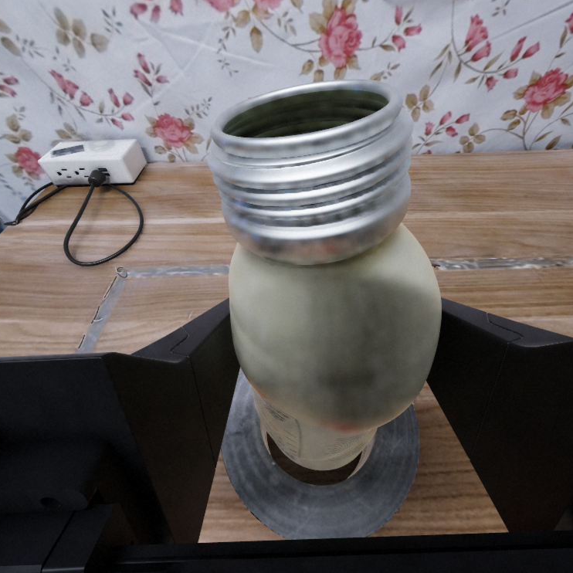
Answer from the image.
> Could you estimate how far the spot at pixel (180, 231) is from the camera?
39.4 centimetres
> Estimate how far the white power strip at pixel (69, 158) lies from the spot at pixel (415, 275) in the physical scene.
56.9 centimetres
> How much more distant than the spot at pixel (415, 275) is the white power strip at pixel (69, 158)?
37.7 centimetres
> The spot at pixel (361, 393) vs the spot at pixel (27, 439): is the first one farther from the camera? Answer yes or no.
yes
> Between the spot at pixel (27, 439) and the spot at pixel (483, 379), how far is it?
9.0 centimetres
> Depth ordering question: the spot at pixel (483, 379) in front of the spot at pixel (567, 257) relative to the camera? Answer yes or no.
yes
